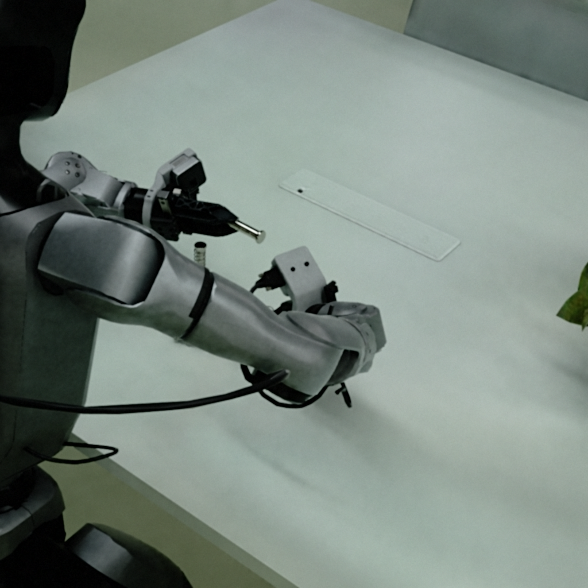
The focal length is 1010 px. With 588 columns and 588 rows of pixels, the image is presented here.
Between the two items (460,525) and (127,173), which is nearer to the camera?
(460,525)

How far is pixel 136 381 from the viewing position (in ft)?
3.944

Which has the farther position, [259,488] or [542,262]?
[542,262]

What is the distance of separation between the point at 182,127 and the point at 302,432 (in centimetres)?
71.0

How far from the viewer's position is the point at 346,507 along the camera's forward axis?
1.075 meters

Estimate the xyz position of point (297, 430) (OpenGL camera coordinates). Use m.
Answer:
(0.004, -0.156, -1.158)

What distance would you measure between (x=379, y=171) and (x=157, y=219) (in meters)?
0.516

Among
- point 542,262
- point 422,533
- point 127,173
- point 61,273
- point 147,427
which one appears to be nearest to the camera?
point 61,273

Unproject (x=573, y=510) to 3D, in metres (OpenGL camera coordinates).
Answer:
(0.303, -0.235, -1.092)

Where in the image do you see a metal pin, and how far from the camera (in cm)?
[245, 228], 120.2 cm

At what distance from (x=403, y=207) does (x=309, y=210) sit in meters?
0.147

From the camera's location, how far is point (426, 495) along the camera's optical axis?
3.593 feet

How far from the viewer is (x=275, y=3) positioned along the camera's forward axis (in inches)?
83.39

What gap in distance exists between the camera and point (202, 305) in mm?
847

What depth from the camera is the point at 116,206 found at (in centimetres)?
122.8

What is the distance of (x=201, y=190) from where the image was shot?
5.039 ft

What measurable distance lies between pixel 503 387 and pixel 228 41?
1.013 metres

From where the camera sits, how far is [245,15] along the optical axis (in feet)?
6.755
